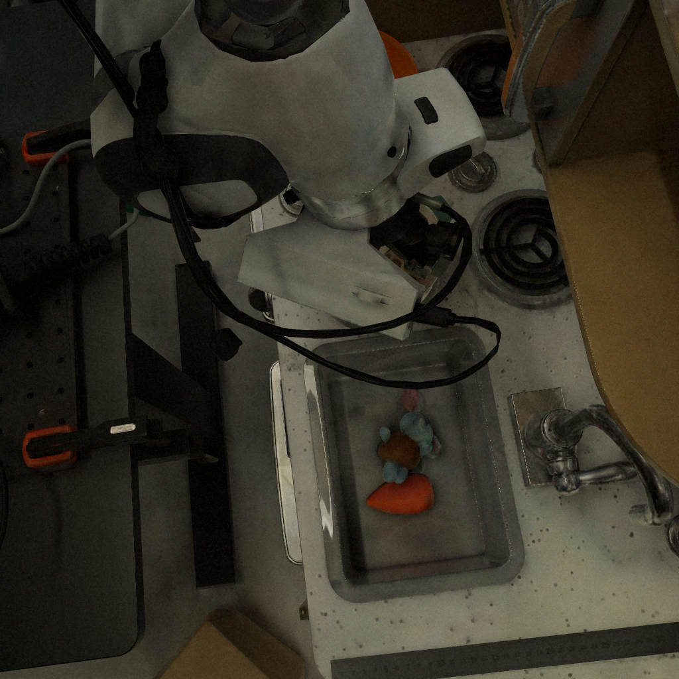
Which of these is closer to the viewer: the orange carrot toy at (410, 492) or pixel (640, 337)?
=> pixel (640, 337)
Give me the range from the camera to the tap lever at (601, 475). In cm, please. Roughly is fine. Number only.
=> 58
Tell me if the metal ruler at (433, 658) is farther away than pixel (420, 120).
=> yes
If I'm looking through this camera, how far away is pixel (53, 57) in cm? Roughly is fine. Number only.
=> 62
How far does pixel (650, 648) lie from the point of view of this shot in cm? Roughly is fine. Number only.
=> 59
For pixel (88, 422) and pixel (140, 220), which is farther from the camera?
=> pixel (140, 220)
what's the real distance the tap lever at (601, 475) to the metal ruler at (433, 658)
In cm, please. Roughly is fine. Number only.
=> 23
